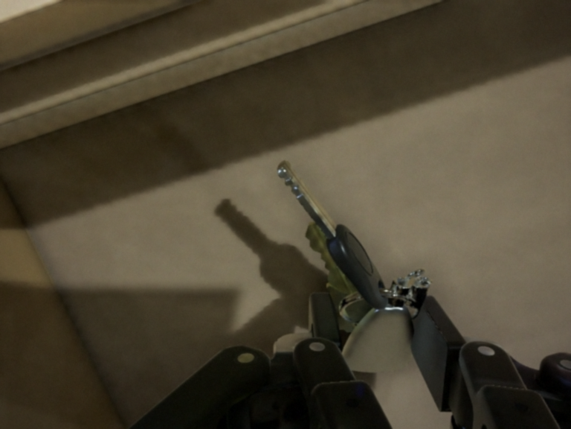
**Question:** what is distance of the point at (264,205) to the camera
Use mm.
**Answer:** 178

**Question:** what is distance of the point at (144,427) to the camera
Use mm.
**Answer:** 91

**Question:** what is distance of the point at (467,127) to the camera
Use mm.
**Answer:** 171

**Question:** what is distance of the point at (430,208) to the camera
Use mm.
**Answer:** 179

